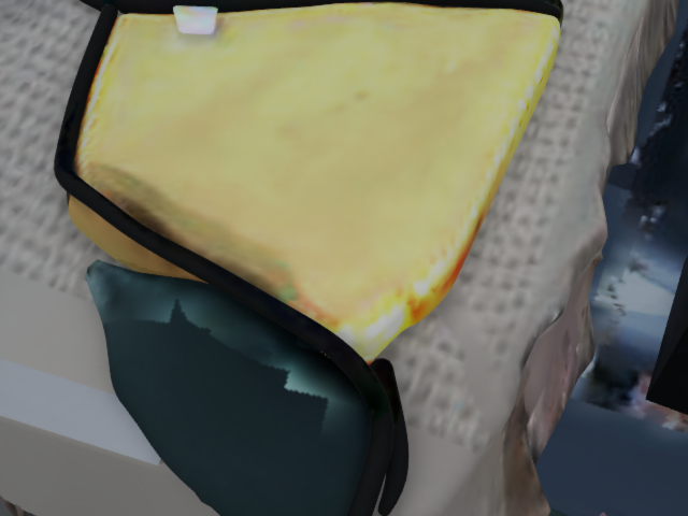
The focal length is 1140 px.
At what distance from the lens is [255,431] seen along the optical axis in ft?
1.315

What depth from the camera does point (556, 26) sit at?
512 mm

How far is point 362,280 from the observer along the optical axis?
432 millimetres

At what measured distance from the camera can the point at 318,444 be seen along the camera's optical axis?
1.310 ft

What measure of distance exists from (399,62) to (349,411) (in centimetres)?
16.8

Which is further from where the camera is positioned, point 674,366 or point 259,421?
point 674,366

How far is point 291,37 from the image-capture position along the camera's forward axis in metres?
0.509

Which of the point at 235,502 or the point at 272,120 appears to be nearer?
the point at 235,502

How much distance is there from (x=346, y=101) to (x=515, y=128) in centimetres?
7.2

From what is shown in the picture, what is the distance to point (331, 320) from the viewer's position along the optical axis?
42.0 centimetres

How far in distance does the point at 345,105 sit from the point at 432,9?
70 mm

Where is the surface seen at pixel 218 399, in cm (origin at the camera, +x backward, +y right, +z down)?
(-40.6, -4.5, 5.0)

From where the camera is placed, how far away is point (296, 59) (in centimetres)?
49.9

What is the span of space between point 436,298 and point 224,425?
99mm

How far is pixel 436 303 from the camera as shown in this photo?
0.447m

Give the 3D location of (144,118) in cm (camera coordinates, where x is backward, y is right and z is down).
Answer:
(-48.4, -8.5, -5.9)

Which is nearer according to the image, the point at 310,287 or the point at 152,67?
the point at 310,287

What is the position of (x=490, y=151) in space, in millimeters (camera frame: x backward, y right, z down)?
(-468, 60, -44)

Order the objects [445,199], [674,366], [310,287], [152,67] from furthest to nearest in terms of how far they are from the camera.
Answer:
1. [674,366]
2. [152,67]
3. [445,199]
4. [310,287]

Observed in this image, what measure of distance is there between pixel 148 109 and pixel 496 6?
16.2cm

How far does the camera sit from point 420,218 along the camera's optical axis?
0.450 meters

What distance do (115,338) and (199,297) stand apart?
3.5cm

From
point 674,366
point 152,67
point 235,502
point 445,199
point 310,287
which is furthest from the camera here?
point 674,366
